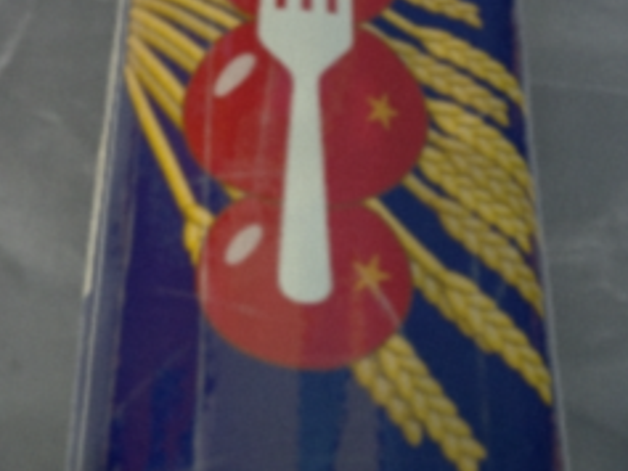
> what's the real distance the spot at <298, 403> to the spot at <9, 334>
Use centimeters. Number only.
7.3
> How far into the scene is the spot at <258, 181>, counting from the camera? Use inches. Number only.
4.3
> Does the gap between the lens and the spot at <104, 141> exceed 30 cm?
no
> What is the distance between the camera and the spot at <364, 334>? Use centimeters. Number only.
9.9
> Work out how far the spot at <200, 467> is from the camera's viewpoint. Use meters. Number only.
0.092
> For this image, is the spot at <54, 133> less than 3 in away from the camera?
no
